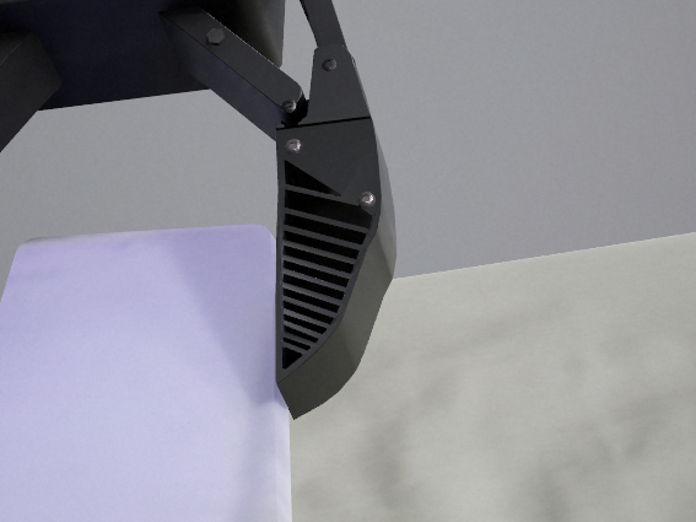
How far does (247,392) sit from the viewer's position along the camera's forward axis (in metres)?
0.569

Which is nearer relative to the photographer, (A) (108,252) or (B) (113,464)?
(B) (113,464)

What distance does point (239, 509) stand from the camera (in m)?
0.539

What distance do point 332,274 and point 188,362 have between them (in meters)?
0.040

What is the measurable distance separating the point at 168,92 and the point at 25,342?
78 mm

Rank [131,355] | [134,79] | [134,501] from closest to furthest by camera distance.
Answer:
[134,501] → [131,355] → [134,79]

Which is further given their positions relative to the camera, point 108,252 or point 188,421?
point 108,252

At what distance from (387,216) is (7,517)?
10.8cm

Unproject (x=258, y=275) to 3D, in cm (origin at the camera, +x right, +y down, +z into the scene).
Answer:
(-2.1, 0.3, 60.3)

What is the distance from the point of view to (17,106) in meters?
0.618

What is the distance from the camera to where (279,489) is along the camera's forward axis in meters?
0.544

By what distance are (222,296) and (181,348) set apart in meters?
0.019

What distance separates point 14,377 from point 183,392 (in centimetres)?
4.2

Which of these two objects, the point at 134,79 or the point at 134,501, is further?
the point at 134,79

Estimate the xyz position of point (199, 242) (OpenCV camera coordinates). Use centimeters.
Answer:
(-3.5, -0.4, 61.7)

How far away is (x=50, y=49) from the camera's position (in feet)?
2.012

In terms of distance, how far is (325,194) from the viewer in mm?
575

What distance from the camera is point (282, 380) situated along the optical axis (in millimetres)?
559

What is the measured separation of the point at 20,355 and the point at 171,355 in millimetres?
36

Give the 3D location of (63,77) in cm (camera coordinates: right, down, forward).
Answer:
(-6.9, -4.4, 62.6)

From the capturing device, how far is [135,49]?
0.616 meters

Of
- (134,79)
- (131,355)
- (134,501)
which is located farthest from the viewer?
(134,79)

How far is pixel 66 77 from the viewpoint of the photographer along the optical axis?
0.626 m
